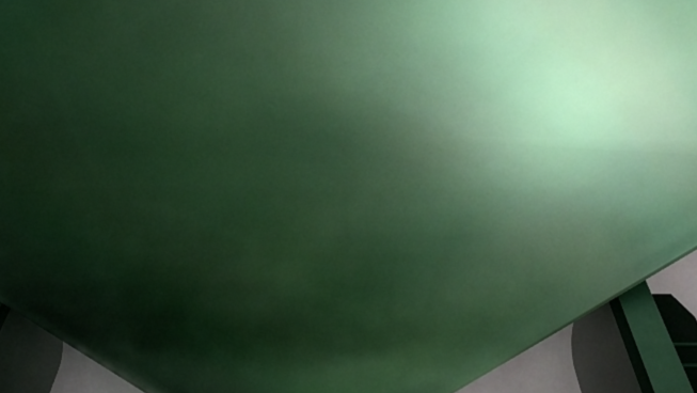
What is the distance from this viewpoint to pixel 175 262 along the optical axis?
0.115m

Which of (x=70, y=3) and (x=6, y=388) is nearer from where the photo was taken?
(x=70, y=3)

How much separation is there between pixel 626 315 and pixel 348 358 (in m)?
0.040

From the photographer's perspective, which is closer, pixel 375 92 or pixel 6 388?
pixel 375 92

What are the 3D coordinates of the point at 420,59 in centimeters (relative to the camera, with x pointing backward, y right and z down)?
(-9.8, 0.8, -1.6)

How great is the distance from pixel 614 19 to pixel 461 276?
4.0cm

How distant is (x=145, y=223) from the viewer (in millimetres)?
111

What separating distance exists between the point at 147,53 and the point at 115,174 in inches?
0.70

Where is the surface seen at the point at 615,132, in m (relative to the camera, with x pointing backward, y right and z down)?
(-0.104, 0.033, -0.008)

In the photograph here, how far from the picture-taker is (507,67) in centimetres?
9.9

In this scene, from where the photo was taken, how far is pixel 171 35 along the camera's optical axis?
0.314 ft

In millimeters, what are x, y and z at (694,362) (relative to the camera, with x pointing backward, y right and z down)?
(-119, 48, 23)

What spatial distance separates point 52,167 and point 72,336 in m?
0.029

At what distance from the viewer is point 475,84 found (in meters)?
0.100

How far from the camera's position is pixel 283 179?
0.108 metres

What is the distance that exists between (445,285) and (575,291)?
0.72 inches

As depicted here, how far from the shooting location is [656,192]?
110mm

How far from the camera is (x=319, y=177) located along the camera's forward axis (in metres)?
0.108

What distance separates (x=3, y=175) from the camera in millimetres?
106
